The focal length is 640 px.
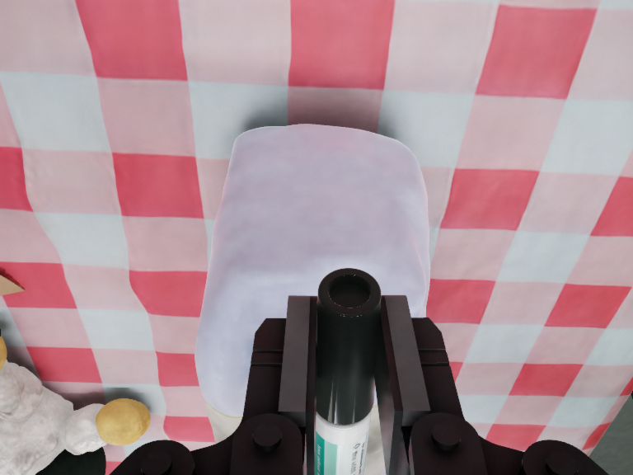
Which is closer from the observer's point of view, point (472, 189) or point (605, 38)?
point (605, 38)

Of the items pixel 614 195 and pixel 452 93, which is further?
pixel 614 195

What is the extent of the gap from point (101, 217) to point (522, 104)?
0.213m

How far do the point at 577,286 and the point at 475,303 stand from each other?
0.191 ft

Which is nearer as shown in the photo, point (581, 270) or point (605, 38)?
point (605, 38)

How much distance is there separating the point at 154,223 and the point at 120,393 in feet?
0.585

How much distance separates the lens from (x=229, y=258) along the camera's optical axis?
0.759ft

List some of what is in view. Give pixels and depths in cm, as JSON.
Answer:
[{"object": "black cylinder", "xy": [355, 384], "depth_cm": 15.1}]

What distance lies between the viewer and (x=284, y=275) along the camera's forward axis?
0.220 metres

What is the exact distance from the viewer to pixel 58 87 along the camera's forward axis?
0.278 meters

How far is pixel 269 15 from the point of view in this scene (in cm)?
25.5

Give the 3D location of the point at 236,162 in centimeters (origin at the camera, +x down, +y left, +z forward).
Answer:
(-3.1, 3.3, 26.6)

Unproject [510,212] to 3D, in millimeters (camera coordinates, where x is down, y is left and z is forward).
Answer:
(-13, -100, 332)

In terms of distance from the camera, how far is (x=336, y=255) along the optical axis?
8.72 inches

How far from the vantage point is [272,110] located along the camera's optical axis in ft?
0.941

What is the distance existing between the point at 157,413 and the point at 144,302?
0.134 meters

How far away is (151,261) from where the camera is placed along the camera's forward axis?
13.97 inches

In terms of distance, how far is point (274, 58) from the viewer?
269 mm
